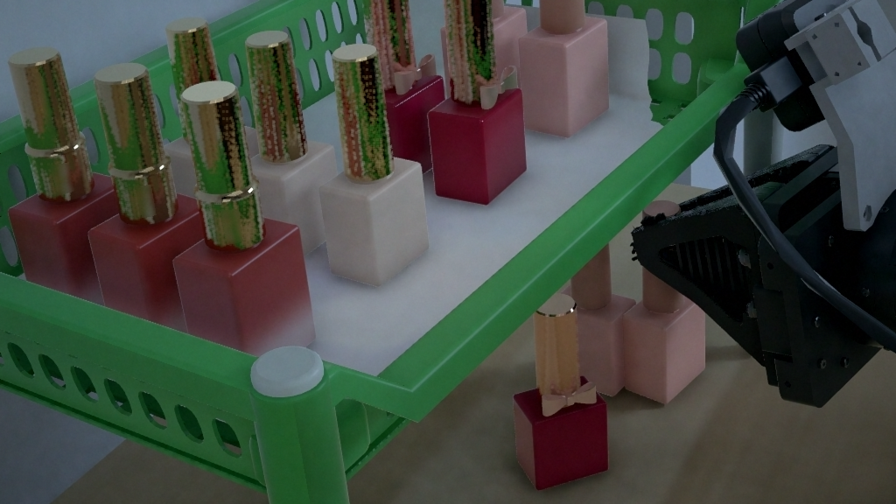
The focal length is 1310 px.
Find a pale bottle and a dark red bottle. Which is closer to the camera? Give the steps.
Pale bottle: pixel (374, 234), depth ≈ 40.6 cm
Dark red bottle: pixel (472, 143), depth ≈ 44.8 cm
Compare the depths: 40.6 < 44.8
Closer to the camera: pale bottle
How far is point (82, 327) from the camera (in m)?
0.324
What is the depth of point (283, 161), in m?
0.424
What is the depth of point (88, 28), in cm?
50.1
